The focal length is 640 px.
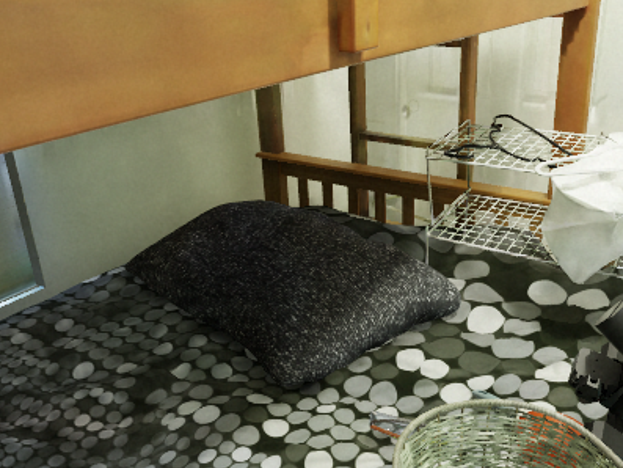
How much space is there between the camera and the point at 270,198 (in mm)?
2253

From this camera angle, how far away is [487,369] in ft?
3.99

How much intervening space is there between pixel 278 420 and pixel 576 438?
55.3cm

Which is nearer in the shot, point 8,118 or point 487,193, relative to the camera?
point 8,118

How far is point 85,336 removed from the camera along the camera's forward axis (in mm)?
1429

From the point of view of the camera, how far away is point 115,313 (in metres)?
1.52

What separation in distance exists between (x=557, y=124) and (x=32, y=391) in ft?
4.31

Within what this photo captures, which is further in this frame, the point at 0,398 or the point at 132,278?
the point at 132,278

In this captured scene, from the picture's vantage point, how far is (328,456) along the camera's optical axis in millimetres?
1027

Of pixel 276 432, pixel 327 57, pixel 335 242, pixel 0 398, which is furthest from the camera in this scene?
pixel 335 242

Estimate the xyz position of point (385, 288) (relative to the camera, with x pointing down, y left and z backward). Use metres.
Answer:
(0.112, -0.153, -1.325)

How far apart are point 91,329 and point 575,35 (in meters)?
1.29

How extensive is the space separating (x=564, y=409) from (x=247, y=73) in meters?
0.84

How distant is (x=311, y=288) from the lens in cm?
129.5

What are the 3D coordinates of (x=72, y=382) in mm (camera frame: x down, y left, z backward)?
(287, 459, -1296)

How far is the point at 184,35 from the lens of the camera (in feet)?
1.67

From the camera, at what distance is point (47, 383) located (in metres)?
1.30
